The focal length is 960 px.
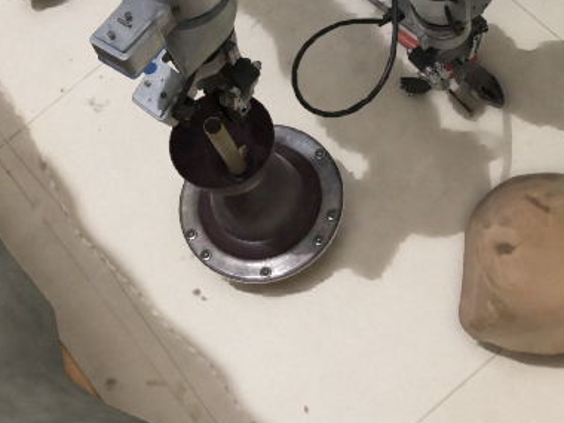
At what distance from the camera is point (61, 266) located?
1.206 meters

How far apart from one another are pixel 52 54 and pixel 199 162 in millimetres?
414

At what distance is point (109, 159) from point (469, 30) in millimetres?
493

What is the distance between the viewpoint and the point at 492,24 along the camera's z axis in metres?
1.200

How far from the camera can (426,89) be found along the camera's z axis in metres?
1.180

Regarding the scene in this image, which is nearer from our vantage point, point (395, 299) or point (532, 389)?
point (532, 389)

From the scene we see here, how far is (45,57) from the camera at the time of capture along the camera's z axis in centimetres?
132.3

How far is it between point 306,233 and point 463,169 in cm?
20.7

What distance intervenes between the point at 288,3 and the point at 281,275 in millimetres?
392

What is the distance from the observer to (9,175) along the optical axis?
1268 mm

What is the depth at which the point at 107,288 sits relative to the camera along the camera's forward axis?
118.2 centimetres

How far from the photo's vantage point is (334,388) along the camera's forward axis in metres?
1.081

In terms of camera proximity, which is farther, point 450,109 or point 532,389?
point 450,109

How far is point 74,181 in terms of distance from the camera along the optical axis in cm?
124.5

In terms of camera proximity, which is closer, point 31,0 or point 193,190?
point 193,190

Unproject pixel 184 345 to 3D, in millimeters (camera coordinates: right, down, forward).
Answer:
(-115, 158, 1136)

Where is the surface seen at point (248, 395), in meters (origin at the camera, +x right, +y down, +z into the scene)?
(-0.038, 0.211, 1.098)
